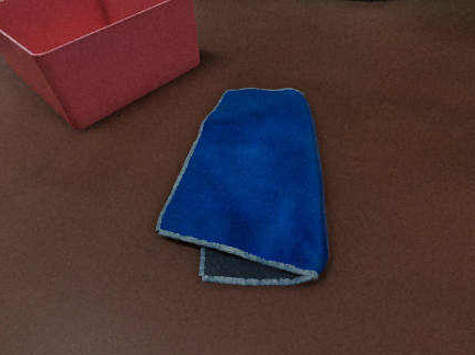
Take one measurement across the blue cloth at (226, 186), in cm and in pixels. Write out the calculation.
True size ≈ 14.0 cm
Edges: (173, 186), (323, 186)
Apparent size = 323 - 173 = 150 px
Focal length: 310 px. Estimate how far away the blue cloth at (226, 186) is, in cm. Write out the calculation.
Distance = focal length × true size / apparent size = 310 × 14.0 / 150 = 28.9 cm
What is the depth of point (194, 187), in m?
0.297
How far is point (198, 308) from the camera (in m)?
0.229
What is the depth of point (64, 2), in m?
0.597
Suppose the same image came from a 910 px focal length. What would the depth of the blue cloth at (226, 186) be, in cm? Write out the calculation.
Distance = focal length × true size / apparent size = 910 × 14.0 / 150 = 84.9 cm
